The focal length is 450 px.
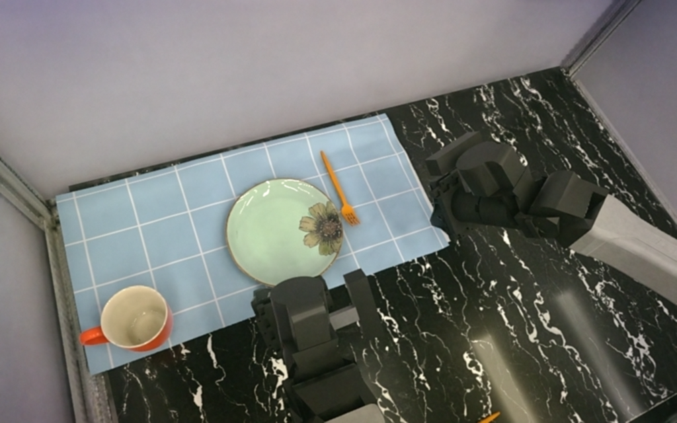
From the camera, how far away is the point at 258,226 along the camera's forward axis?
77.2cm

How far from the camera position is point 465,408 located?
2.339 feet

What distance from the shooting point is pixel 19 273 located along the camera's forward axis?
658 mm

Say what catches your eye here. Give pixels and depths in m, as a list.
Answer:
- orange fork [349, 209]: 0.820 m
- orange mug [141, 322]: 0.677 m
- light green plate [308, 240]: 0.777 m

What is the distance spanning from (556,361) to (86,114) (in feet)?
2.796

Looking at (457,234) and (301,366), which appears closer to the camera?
(301,366)

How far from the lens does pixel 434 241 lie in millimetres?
826

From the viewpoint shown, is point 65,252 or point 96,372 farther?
point 65,252

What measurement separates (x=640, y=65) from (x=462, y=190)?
665 mm

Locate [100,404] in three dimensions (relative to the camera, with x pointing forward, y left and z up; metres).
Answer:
(0.647, 0.345, -0.281)

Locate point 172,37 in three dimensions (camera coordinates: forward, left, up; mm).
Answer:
(587, 219, 230)

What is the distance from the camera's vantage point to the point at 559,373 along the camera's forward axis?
2.504 ft

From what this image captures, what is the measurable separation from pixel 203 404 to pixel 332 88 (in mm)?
579

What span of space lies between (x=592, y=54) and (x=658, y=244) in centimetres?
75.3

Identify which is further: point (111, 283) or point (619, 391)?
point (619, 391)

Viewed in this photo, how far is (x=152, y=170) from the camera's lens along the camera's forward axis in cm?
79.5

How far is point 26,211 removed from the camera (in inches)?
28.25

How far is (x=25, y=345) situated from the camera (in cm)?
60.8
